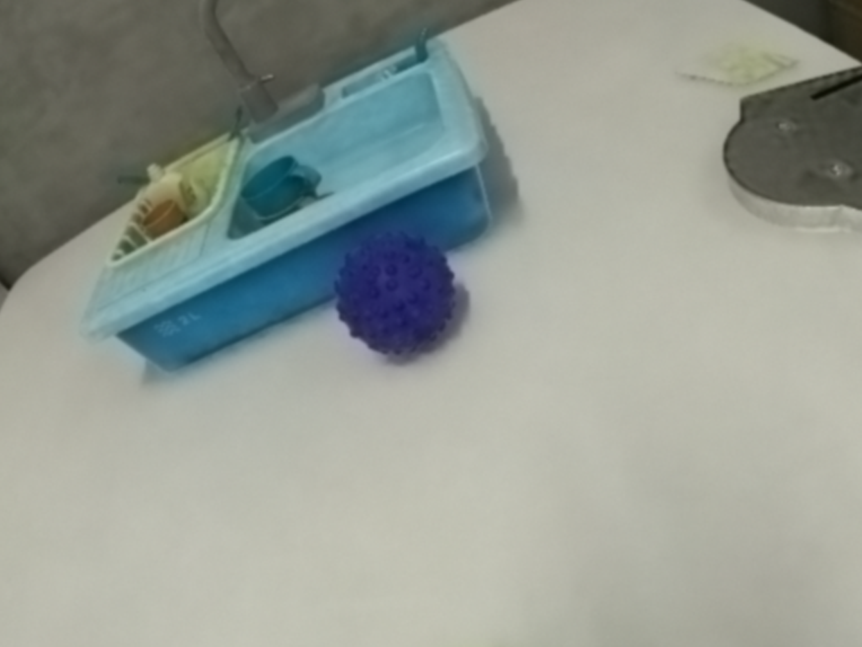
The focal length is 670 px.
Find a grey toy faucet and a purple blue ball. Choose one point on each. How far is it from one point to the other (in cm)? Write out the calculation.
Grey toy faucet: pixel (252, 97), depth ≈ 61.9 cm
Purple blue ball: pixel (394, 275), depth ≈ 43.5 cm
Gap across the image ≈ 24.8 cm
Depth gap = 61.9 - 43.5 = 18.4 cm
Straight-line distance = √(gap across the image² + depth gap²) = √(24.8² + 18.4²) = 30.9 cm
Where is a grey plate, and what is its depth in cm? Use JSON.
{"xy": [835, 128], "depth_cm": 43.5}
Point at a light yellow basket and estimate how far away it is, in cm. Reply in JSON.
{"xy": [211, 164], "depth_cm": 67.6}
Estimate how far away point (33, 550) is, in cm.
51.1
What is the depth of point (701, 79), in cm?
58.7
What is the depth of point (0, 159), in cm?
91.4
